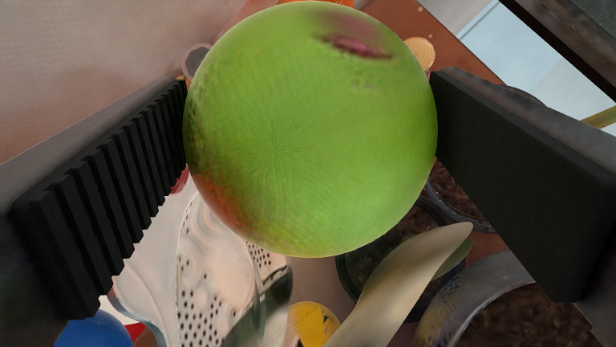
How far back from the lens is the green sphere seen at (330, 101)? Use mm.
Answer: Along the camera's viewing axis, the green sphere seen at (330, 101) is 68 mm out.
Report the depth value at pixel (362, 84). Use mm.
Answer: The depth of pixel (362, 84) is 70 mm.
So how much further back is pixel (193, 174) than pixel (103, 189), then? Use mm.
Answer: Along the optical axis, pixel (193, 174) is offset behind pixel (103, 189) by 30 mm.
